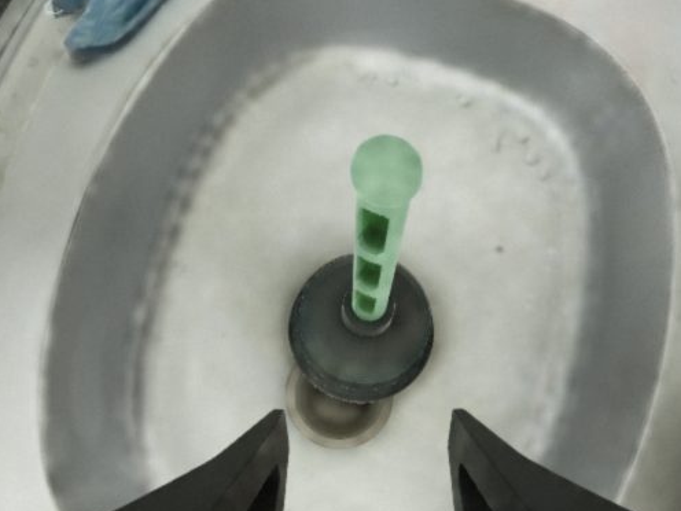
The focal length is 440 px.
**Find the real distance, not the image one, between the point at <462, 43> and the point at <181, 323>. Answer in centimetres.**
27.1

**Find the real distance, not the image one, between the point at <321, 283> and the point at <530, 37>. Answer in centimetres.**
20.0

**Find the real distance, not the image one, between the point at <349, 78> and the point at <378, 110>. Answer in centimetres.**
3.4

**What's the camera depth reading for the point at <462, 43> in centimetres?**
27.0

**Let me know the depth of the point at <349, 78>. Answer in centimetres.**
31.4

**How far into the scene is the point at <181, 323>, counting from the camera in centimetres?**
29.4

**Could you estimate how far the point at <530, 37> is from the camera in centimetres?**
23.7

